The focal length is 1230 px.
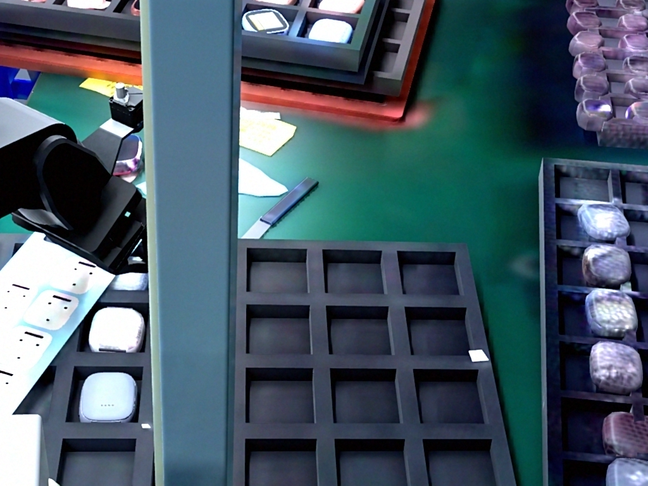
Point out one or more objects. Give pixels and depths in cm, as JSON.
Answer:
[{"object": "yellow sheet", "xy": [263, 123], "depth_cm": 138.0}, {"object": "grey rounded square block", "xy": [110, 395], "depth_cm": 98.0}, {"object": "dark blue knife", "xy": [292, 198], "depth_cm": 126.7}]

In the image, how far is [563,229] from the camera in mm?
1242

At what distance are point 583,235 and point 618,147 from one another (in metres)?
0.195

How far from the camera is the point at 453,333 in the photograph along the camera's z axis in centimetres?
109.1

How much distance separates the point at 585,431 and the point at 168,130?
0.605 m

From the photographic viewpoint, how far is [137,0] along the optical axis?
1.385 meters

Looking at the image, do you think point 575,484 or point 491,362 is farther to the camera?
point 491,362

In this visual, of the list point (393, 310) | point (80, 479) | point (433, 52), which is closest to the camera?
point (80, 479)

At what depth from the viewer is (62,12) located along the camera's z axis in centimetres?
136.4

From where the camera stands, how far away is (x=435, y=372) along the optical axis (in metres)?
1.036

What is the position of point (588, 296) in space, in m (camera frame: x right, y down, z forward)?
(0.245, 0.049, 1.136)

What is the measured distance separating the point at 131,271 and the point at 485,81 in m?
0.623

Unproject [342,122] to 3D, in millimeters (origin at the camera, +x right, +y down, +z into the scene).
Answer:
(21, -137, 1395)

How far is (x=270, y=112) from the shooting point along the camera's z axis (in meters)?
1.403

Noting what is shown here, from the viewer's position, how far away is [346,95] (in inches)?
55.80

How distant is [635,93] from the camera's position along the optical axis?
1.417 metres

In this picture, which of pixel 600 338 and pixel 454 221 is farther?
pixel 454 221

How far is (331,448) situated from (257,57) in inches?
21.56
